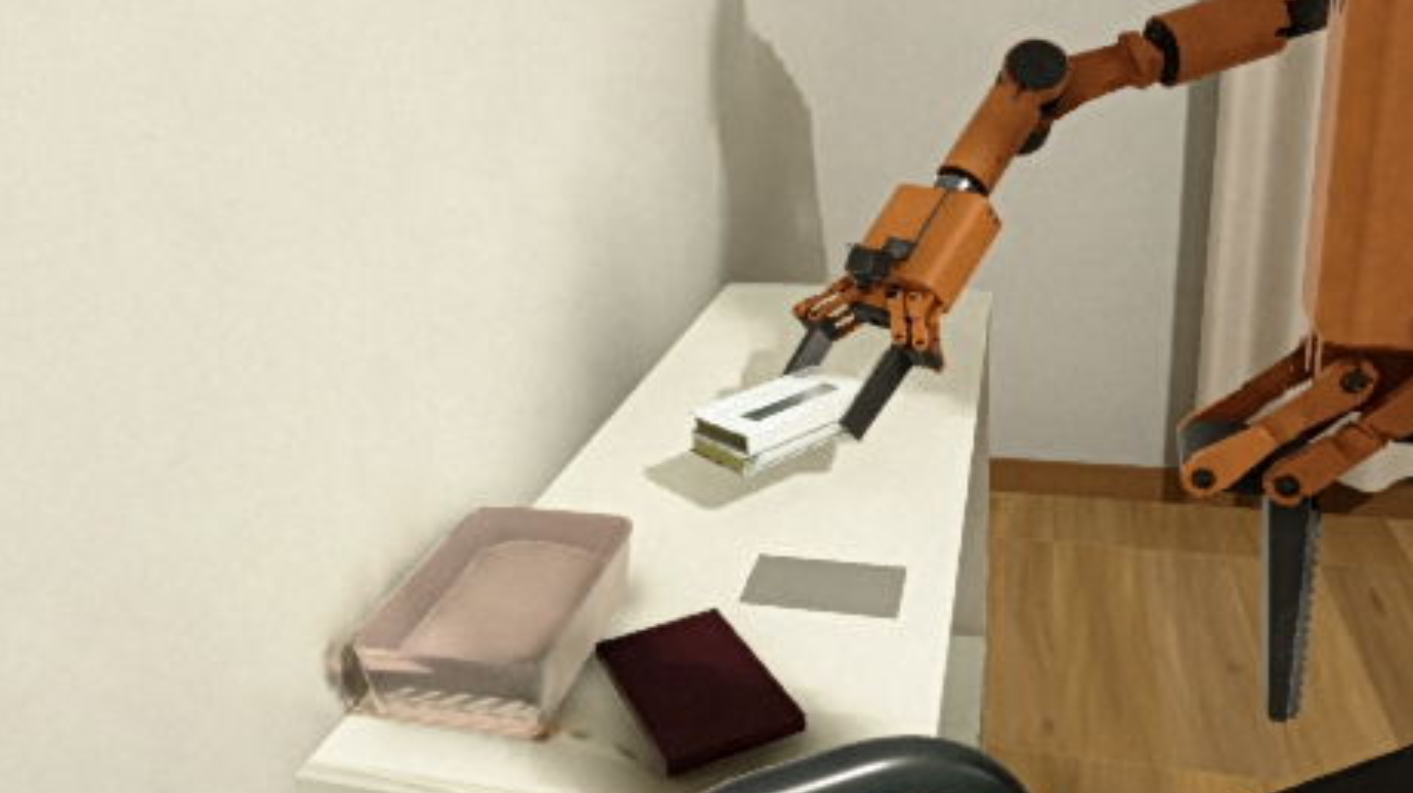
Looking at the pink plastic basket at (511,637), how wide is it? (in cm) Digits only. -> 12.2
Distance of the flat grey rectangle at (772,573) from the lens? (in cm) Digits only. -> 66.6
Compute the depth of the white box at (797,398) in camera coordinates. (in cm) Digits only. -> 79.4
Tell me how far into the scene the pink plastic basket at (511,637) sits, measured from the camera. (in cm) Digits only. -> 56.8
